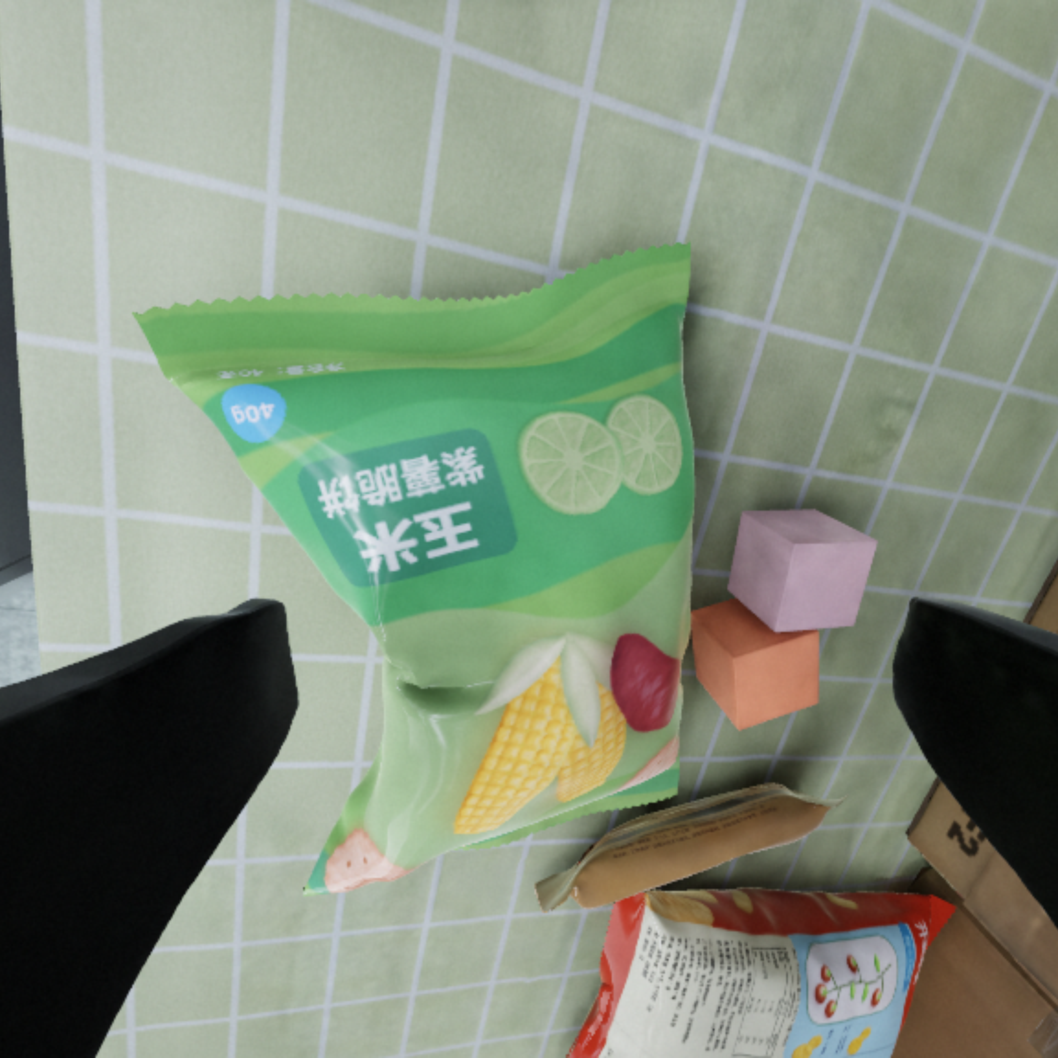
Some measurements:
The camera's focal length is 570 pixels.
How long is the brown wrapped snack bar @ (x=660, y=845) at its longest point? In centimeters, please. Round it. 13 cm
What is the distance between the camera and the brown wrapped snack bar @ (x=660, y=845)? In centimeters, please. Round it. 24 cm
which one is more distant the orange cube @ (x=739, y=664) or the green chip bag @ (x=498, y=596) the orange cube
